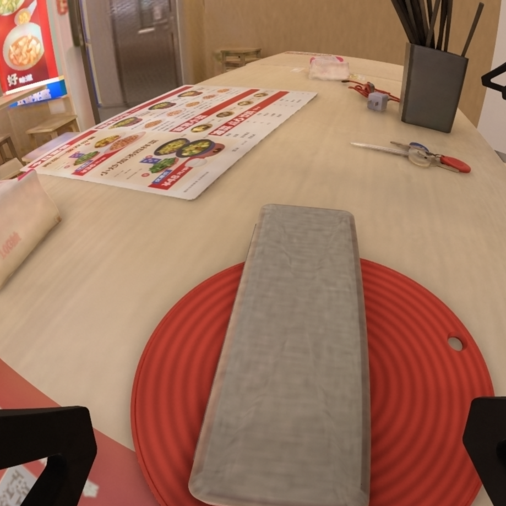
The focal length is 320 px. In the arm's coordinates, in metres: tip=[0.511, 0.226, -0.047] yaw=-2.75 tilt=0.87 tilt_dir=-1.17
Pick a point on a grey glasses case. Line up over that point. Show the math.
Grey glasses case: pixel (275, 433)
Where the gripper would land: (282, 465)
Offset right in the image ≈ -0.003 m
Offset up in the image ≈ 0.012 m
Image right, in the arm's axes = (cos(yaw), sin(yaw)) = (cos(-2.75), sin(-2.75)) = (-0.924, -0.382)
Image up, in the arm's axes = (-sin(yaw), cos(yaw)) = (0.382, -0.924)
Move = offset right · image right + offset up · image up = -0.003 · (-0.924, -0.382) + 0.012 · (0.382, -0.924) = (0.007, -0.010) m
Goal = tip + move = (0.511, 0.226) + (0.007, -0.010) = (0.518, 0.216) m
Distance to move = √(0.007² + (-0.010)²) = 0.012 m
Lined up already (within 0.02 m)? 0.012 < 0.02, so yes
